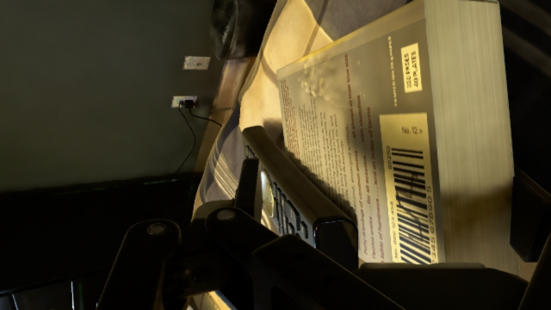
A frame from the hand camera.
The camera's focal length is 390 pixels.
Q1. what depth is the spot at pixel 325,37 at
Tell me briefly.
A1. 27.6 centimeters.

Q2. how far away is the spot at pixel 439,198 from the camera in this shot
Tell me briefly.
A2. The depth is 12.6 centimeters.

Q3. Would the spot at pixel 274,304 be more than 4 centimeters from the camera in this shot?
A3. yes

